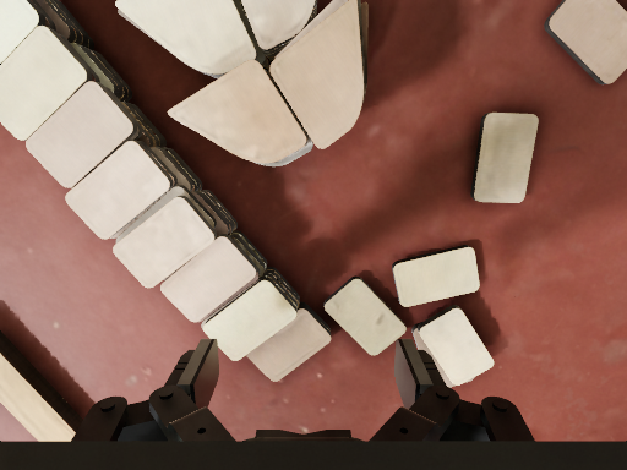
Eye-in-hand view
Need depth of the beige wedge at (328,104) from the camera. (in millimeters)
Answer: 167 millimeters.
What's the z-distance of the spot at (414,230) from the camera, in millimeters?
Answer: Close to 229 millimeters.
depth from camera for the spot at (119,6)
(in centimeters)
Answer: The camera is 16.2 centimeters from the spot at (119,6).
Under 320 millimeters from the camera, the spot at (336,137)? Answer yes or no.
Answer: yes
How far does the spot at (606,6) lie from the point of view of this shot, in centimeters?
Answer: The depth is 19.4 centimeters.
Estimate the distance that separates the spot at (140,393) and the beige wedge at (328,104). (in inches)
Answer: Just about 8.6 inches.
